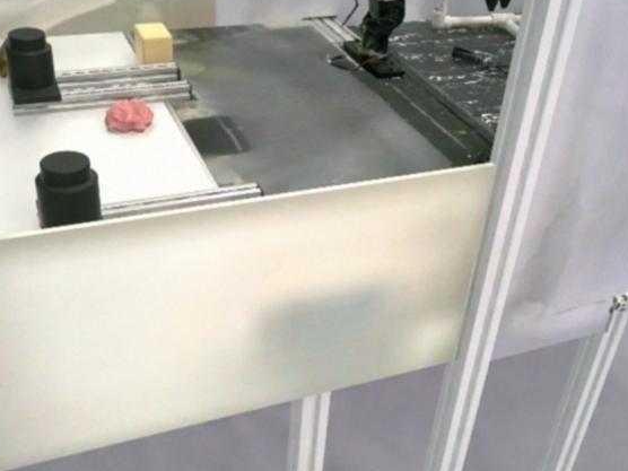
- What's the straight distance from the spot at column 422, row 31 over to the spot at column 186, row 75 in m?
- around 0.68m
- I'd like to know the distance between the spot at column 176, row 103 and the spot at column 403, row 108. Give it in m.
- around 0.46m
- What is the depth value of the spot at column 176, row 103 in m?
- around 1.57m
